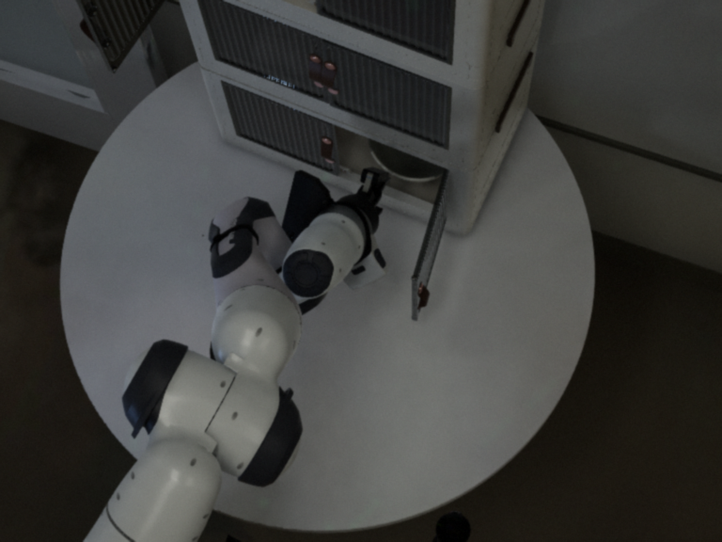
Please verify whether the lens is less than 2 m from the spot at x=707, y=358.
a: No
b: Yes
a
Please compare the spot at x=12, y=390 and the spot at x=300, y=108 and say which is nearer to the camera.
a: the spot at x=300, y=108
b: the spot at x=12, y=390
a
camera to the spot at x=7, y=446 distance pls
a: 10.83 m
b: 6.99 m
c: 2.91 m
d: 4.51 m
c
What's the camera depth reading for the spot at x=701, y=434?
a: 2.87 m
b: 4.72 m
a
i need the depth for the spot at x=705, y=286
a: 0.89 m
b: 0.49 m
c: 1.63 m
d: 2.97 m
d
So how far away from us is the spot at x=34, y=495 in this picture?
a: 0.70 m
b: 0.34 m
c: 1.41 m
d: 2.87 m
d
